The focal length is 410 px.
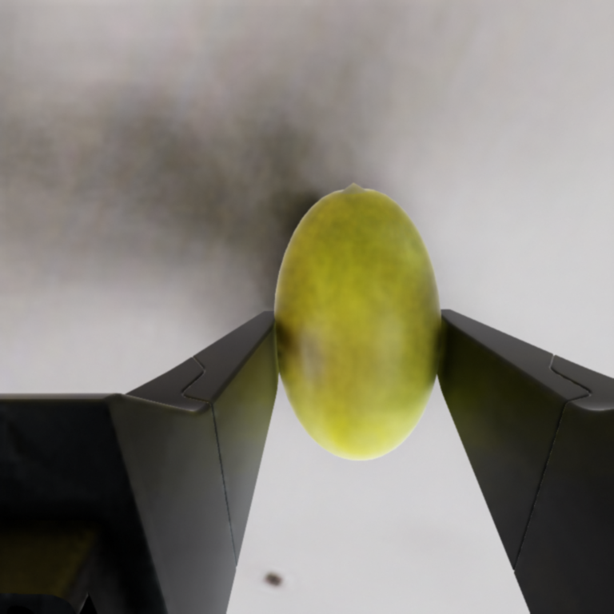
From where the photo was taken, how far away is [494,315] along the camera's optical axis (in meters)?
0.135

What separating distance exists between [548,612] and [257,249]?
10.5 centimetres

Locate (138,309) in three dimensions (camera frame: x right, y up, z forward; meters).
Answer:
(-0.056, -0.001, 0.138)

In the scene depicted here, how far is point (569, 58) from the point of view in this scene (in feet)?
0.340

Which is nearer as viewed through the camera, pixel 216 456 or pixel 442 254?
pixel 216 456

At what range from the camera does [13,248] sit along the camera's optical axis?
0.425ft

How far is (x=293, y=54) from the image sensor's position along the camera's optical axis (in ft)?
0.345

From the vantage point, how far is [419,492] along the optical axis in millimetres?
170

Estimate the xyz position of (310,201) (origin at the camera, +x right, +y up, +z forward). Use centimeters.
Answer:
(0.1, 3.1, 12.1)

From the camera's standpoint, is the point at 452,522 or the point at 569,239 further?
the point at 452,522

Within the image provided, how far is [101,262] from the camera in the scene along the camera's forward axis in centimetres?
13.1

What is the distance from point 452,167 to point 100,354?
13.1 centimetres

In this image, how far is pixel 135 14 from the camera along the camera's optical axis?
0.336 feet

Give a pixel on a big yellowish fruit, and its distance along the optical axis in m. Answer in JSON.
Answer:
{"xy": [336, 358], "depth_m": 0.086}

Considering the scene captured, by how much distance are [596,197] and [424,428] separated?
9.5cm

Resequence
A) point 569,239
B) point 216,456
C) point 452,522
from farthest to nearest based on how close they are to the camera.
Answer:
point 452,522 > point 569,239 > point 216,456

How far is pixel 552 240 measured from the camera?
124mm

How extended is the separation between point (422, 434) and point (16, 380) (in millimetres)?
153
